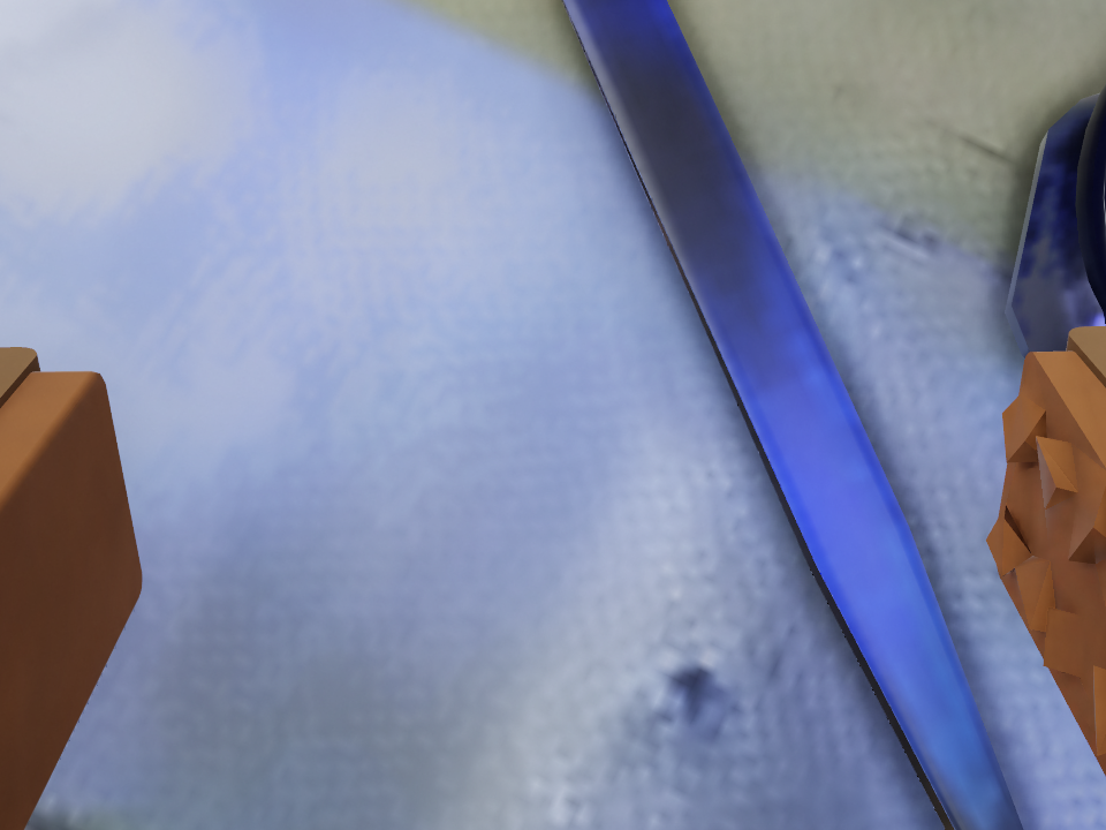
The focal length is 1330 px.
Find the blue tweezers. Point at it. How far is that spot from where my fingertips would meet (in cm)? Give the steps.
Where the fingertips would meet: pixel (561, 469), depth ~ 6.5 cm
Blue tweezers: pixel (786, 397), depth ~ 12.5 cm
Forward = object depth - fingertip depth = 12.5 - 6.5 = 6.0 cm
Right of the fingertips ~ 1.9 cm
Down from the fingertips ~ -0.4 cm
Total distance = sqrt(forward**2 + right**2 + down**2) = sqrt(6.0**2 + 1.9**2 + (-0.4)**2) = 6.3 cm
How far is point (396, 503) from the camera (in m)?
0.130
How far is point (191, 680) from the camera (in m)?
0.127
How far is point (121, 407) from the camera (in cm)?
13.0
